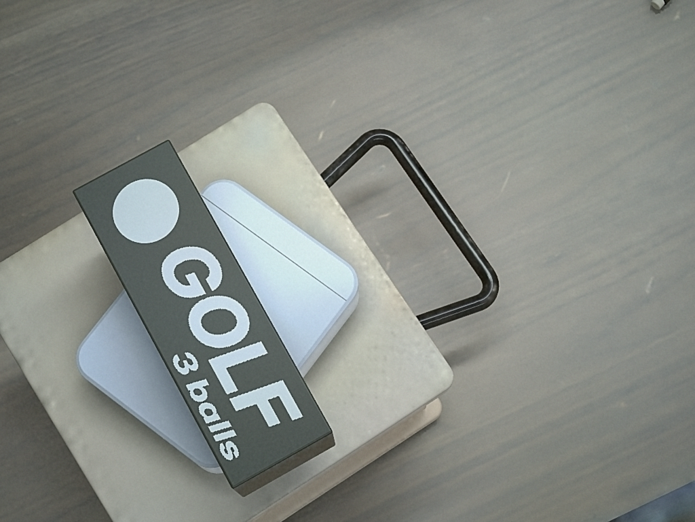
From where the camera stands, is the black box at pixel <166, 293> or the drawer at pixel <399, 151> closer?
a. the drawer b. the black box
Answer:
b
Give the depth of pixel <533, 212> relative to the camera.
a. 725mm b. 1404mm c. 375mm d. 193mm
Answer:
a
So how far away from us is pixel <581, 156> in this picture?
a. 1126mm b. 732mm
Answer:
b
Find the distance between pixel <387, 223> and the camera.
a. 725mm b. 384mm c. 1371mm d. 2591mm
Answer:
a
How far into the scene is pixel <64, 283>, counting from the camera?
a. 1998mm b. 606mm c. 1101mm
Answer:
b
